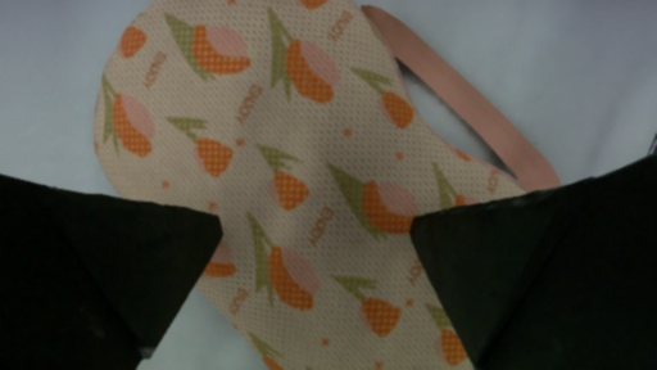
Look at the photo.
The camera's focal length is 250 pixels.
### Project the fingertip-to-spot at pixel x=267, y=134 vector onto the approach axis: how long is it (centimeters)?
Approx. 3.8cm.

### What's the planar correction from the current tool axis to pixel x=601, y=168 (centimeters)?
20.3cm right / 1.9cm down.

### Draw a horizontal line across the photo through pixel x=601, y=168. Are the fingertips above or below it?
Below.

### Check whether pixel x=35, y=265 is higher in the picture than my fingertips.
No.

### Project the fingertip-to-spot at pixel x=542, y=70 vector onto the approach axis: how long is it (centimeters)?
Approx. 11.2cm.

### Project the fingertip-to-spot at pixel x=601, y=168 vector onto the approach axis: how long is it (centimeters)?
Approx. 7.5cm.

